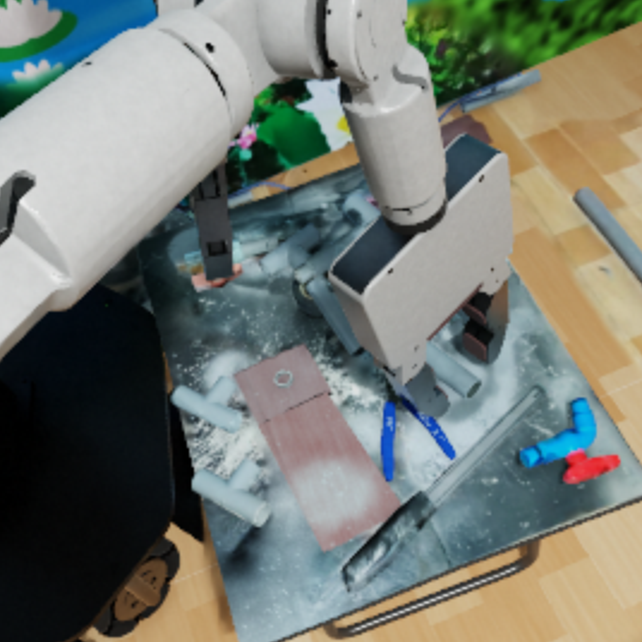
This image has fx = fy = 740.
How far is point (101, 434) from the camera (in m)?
0.90
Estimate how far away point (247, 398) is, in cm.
83.6
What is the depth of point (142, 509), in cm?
83.5
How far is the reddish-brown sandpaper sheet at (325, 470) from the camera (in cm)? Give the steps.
Physical size ≈ 8.7 cm
Opposite edges: (292, 488), (366, 450)
Size in pixels = √((366 − 292)² + (488 − 450)²) = 83 px
Distance = focal length × physical size ÷ size in pixels = 740 × 8.7 ÷ 83 = 77.6 cm
